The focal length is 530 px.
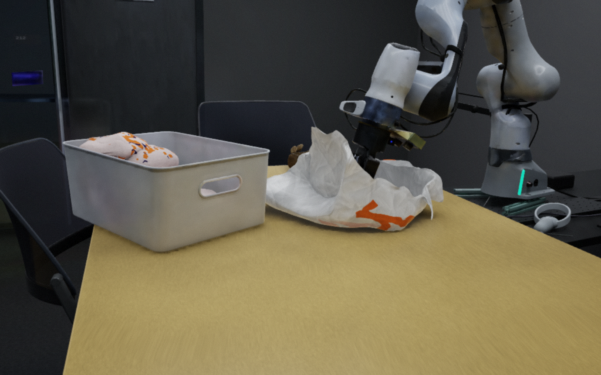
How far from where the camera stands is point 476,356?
2.147ft

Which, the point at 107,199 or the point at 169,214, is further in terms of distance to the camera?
the point at 107,199

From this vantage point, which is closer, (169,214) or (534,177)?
(169,214)

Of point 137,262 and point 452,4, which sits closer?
point 137,262

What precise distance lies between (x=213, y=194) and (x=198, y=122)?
0.900 metres

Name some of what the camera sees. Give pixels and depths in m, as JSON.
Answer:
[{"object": "light grey plastic bin", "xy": [166, 216], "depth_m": 0.951}, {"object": "controller", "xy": [548, 222], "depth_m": 1.376}, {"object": "white plastic bag", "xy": [316, 187], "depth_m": 1.215}]

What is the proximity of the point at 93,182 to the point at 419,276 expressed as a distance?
677 mm

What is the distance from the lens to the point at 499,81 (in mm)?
1532

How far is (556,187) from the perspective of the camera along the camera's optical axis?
1857 mm

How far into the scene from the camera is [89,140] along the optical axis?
1179mm

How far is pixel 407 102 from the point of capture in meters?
1.187

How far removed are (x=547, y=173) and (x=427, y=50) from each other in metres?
0.870

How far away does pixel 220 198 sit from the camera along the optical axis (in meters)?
1.036

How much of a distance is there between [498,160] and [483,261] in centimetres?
68.2

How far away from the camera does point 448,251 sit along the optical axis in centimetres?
101.3

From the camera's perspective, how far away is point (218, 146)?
123.5 cm

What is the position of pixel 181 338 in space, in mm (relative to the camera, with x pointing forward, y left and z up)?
(680, 154, -196)

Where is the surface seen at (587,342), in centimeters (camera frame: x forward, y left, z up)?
(69.3, -37.7, -20.4)
